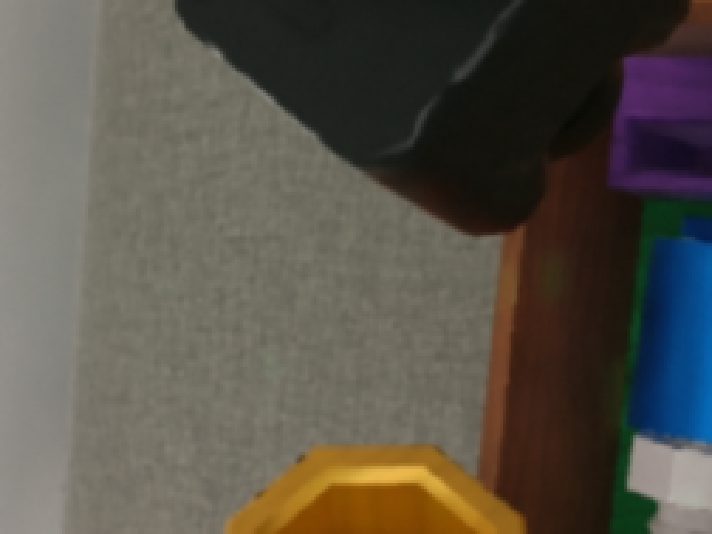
How much farther off is the spot at pixel (x=12, y=241) than the spot at pixel (x=306, y=326)? A rough figure will do. Roughly 27 centimetres.
How much farther off is the spot at pixel (x=202, y=216) than the spot at pixel (x=614, y=40)? A rough figure will do. Roughly 42 centimetres.
How much farther off is the spot at pixel (x=94, y=151) than the spot at pixel (x=453, y=450)? A rough figure will do. Roughly 14 centimetres.
What's the z-distance of the spot at pixel (x=94, y=241) from the camera? A rough figure will do. It's roughly 63 centimetres from the lens.
Checking: how far is the spot at pixel (x=12, y=241) from the spot at pixel (x=202, y=216)? A rough figure will do. Around 26 centimetres.
